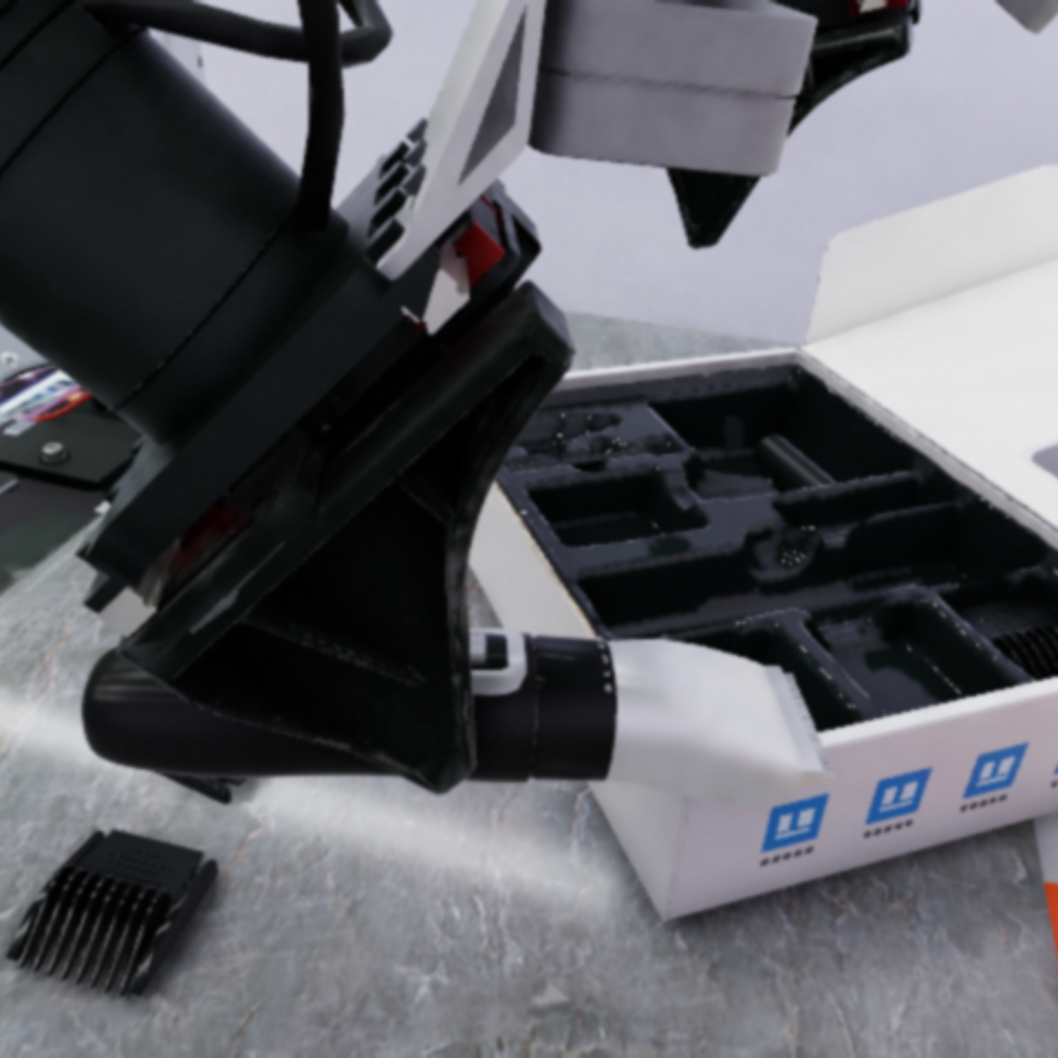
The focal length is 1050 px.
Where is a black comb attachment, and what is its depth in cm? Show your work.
Position in the image: (104, 867)
Edge pixels: (52, 875), (171, 947)
Size in pixels = √((171 - 52)² + (947 - 875)²) = 139 px
Real size ≈ 4.3 cm
Distance from the camera = focal length × real size / size in pixels = 1050 × 4.3 / 139 = 32.5 cm
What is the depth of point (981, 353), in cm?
52.1
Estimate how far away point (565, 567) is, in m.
0.40
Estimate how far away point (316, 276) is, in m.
0.18
